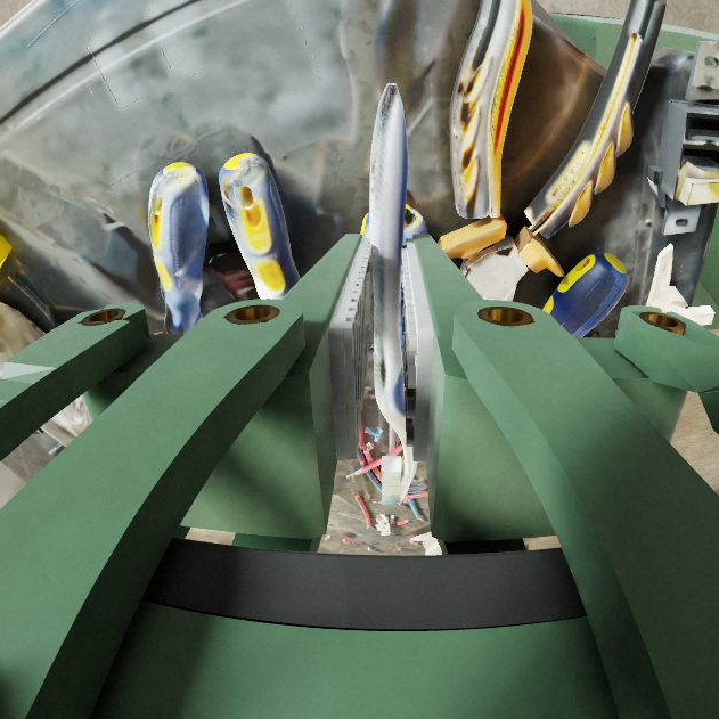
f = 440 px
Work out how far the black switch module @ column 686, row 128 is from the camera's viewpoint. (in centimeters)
12.5 cm.

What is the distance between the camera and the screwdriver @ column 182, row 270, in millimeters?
181 mm.

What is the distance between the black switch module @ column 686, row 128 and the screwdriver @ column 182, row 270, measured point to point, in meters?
0.220 m.

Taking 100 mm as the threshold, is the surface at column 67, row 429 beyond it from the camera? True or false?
True.

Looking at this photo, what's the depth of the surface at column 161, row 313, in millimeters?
231 mm.

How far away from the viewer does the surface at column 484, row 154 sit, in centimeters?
14.7 cm.

